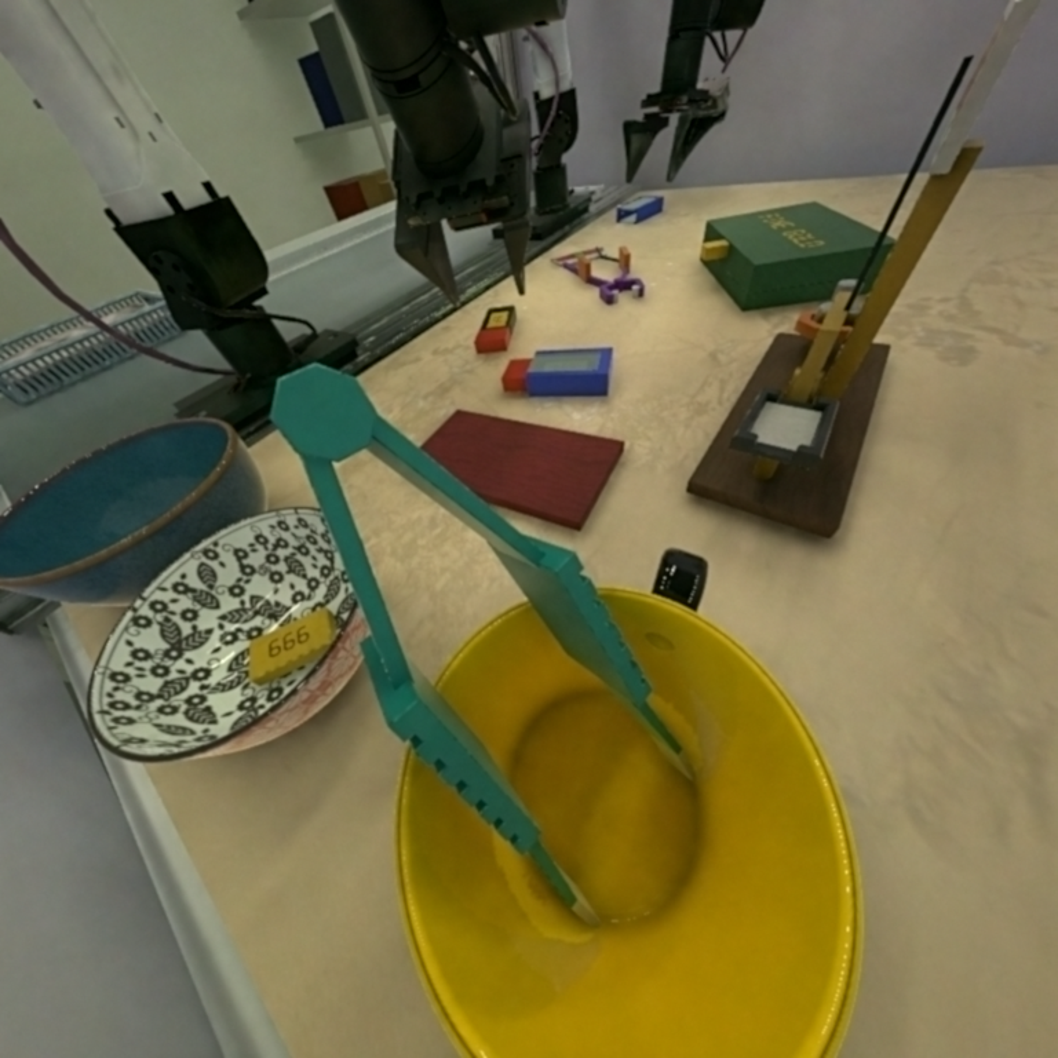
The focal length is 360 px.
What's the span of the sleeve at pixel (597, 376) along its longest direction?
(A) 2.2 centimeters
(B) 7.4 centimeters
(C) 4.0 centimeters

B

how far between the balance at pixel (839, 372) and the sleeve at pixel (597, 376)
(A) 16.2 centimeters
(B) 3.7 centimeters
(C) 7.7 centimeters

A

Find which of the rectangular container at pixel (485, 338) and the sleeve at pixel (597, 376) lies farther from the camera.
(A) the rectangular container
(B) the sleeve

A

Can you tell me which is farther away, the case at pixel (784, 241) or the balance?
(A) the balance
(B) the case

B

